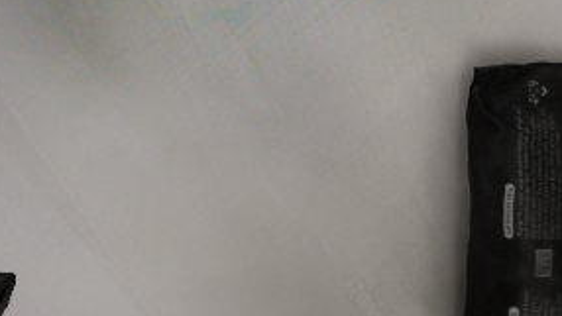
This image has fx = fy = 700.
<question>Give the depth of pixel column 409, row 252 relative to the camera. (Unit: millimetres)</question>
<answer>319 mm</answer>
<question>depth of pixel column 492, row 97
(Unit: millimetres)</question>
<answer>296 mm</answer>
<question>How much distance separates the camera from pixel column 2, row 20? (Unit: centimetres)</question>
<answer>27.2 cm</answer>
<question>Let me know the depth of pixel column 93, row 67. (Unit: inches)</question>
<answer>11.1 in</answer>
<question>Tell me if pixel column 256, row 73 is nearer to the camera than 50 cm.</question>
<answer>yes</answer>
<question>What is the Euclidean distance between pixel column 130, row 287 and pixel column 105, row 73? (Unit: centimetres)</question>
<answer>9.2 cm</answer>
